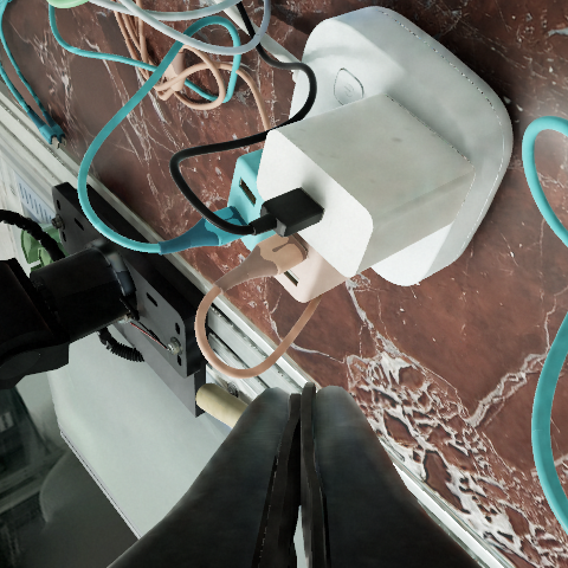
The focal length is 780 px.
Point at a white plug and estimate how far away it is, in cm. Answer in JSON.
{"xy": [354, 204], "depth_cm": 25.3}
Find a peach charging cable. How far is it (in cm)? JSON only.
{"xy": [200, 317], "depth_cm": 27.7}
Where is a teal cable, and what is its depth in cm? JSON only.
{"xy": [562, 350], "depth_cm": 15.8}
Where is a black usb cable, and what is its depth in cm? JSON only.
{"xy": [301, 66], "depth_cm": 32.1}
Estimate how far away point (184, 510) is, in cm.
6.5
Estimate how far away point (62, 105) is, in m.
0.65
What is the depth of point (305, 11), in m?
0.36
